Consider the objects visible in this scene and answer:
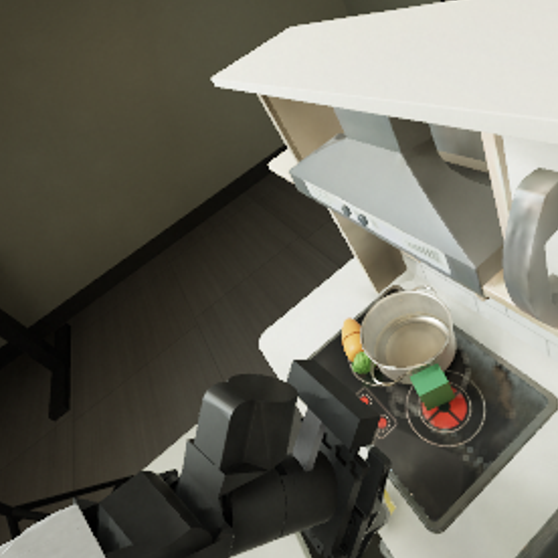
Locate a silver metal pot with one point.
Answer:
(409, 324)

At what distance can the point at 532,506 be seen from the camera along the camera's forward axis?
392 millimetres

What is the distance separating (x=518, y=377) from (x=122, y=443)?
1.42 m

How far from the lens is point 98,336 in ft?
6.98

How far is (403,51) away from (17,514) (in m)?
1.11

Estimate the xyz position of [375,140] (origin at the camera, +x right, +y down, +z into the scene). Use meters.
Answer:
(0.085, -0.125, 0.312)

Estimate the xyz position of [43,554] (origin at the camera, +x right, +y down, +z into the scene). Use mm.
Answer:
(-120, 137, 246)

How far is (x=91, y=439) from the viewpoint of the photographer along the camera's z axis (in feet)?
5.39

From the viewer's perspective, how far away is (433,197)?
271mm

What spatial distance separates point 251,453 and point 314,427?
0.07 m

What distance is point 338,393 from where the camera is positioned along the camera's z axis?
0.34 meters

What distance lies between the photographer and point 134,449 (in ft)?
4.93

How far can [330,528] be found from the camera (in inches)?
14.57

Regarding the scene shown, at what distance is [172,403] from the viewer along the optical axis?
5.097 ft
